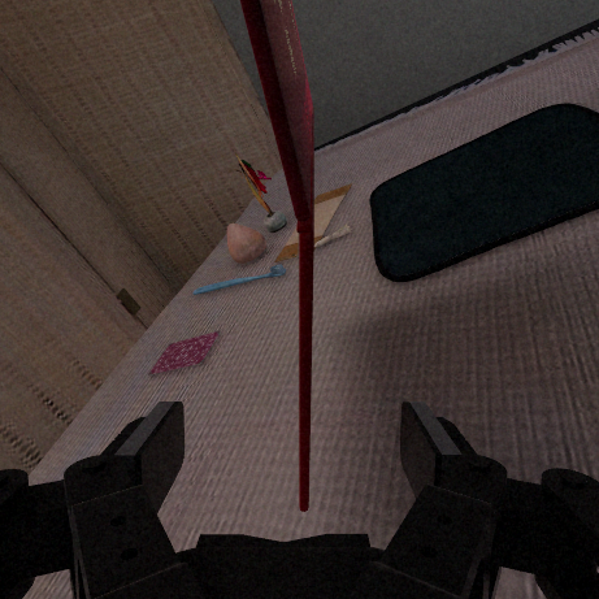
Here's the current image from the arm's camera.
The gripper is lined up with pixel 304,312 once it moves 0 cm right and 4 cm up.
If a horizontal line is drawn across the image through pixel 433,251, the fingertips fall below it.
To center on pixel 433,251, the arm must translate right.
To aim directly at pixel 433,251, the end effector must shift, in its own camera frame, up.
